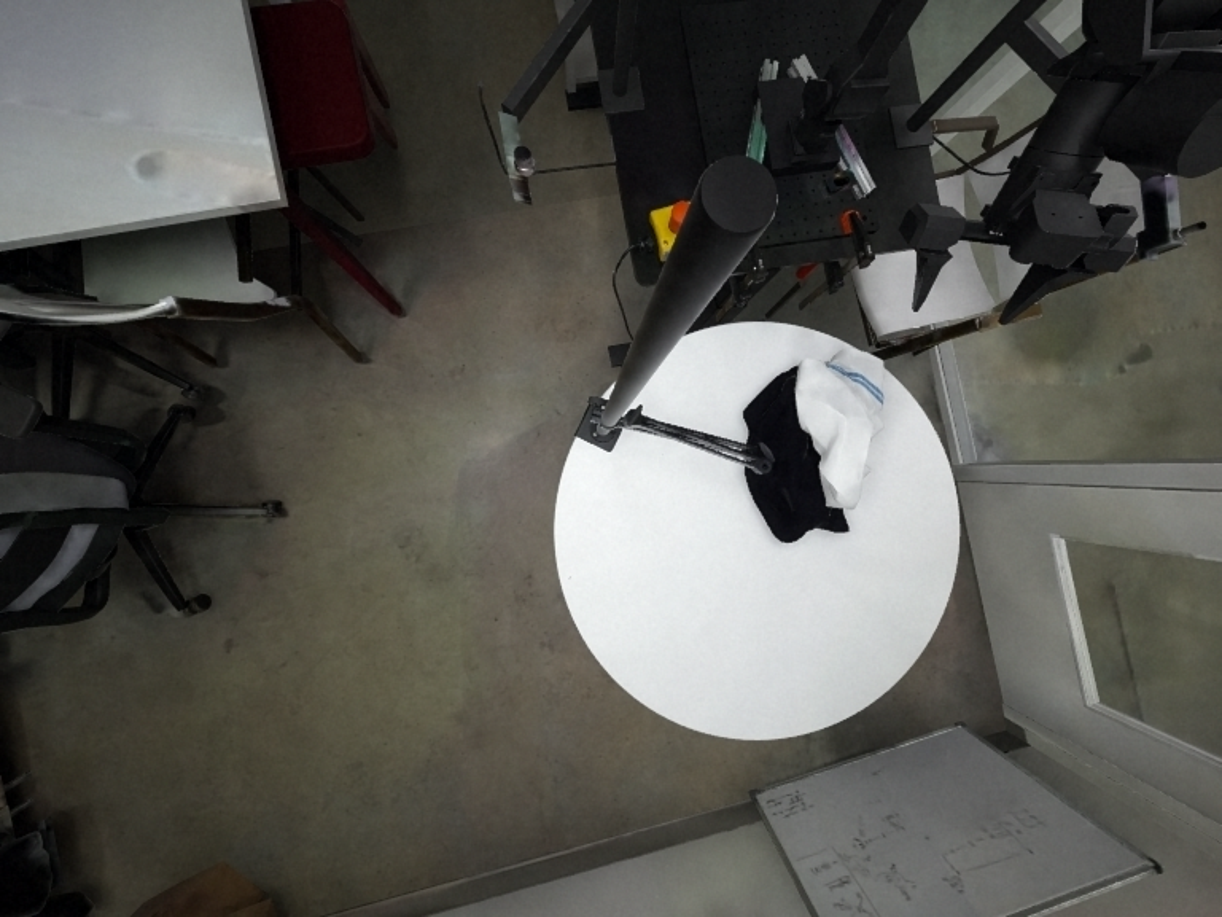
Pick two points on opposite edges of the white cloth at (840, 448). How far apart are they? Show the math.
True span ≈ 33.4 cm
Edge pixels: (840, 350), (840, 507)
Span in pixels = 507 − 350 = 157 px
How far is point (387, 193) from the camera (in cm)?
156.7
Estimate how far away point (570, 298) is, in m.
1.61
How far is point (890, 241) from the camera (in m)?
0.82
